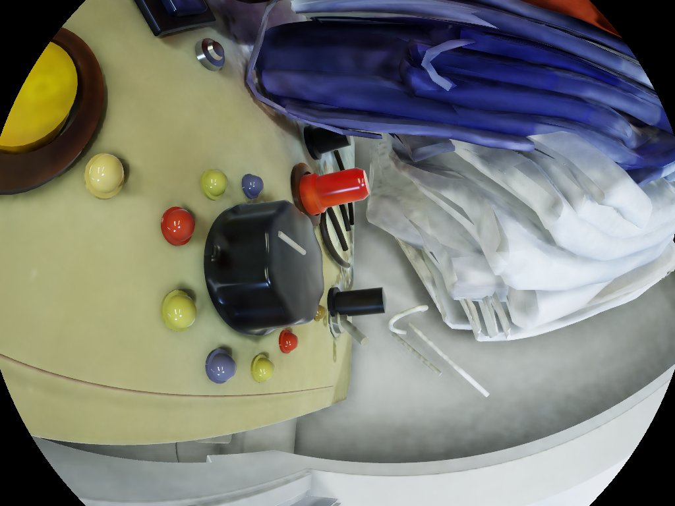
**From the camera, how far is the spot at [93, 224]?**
1.8 cm

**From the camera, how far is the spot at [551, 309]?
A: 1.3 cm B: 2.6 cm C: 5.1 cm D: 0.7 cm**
C: 5.1 cm

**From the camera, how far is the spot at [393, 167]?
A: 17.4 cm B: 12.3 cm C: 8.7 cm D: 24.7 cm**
C: 8.7 cm

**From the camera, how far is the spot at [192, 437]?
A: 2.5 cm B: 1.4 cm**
A: 2.5 cm

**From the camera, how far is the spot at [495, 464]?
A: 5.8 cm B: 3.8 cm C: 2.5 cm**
B: 3.8 cm

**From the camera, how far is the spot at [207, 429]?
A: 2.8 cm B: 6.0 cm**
A: 2.8 cm

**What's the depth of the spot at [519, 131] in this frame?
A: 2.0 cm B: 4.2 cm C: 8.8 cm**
B: 4.2 cm

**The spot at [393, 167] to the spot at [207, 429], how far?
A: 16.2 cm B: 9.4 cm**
B: 9.4 cm

